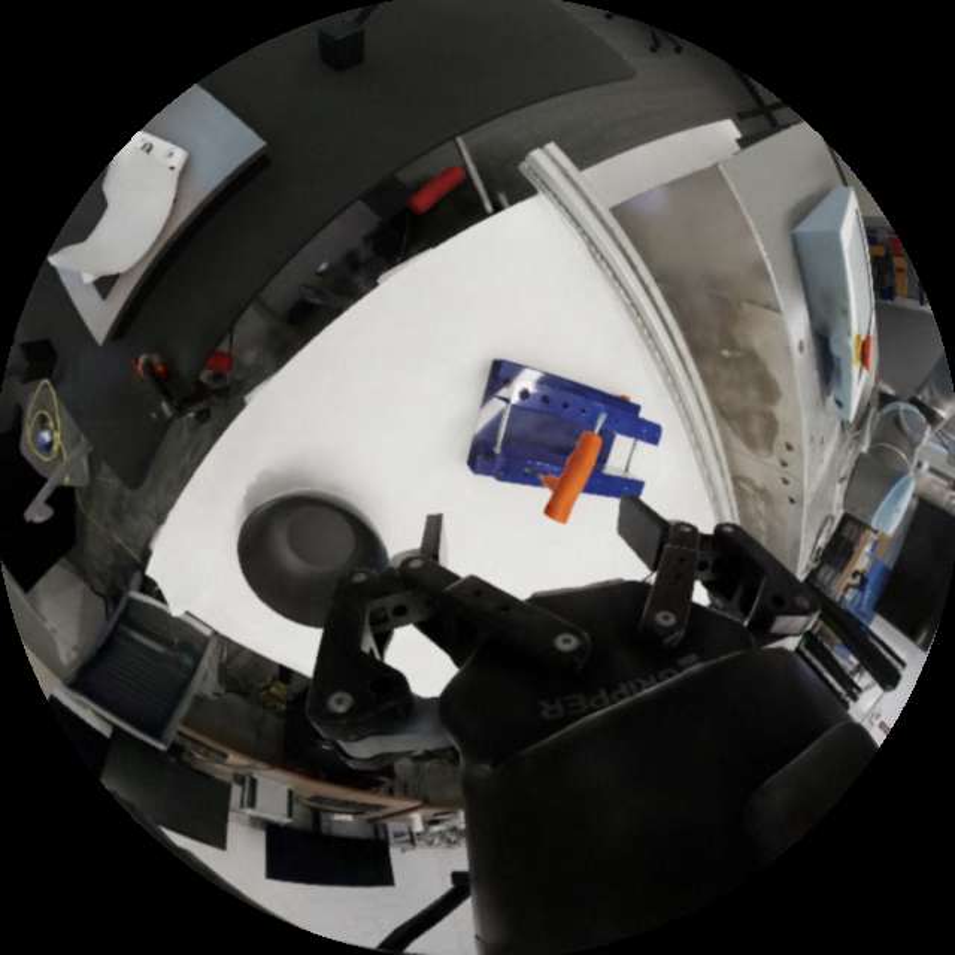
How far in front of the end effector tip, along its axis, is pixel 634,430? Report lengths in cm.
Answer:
Around 16.2 cm forward.
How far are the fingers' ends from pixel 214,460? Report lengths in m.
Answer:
approx 0.327 m
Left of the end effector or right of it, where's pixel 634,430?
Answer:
I'm going with right.
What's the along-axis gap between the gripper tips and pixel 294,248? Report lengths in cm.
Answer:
18.6 cm in the pointing direction.
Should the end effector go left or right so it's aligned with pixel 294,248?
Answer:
Should be left.
